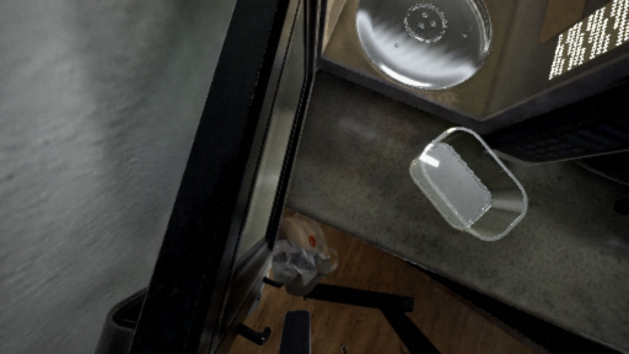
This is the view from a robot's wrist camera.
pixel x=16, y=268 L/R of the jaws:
left
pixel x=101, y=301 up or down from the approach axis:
down
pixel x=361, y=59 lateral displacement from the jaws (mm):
right: 94
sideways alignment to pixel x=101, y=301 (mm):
left: 205
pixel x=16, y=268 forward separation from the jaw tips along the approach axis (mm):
36
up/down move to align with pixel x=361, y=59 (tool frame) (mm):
up: 219
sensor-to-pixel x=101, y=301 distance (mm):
191
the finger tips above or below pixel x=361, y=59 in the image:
below
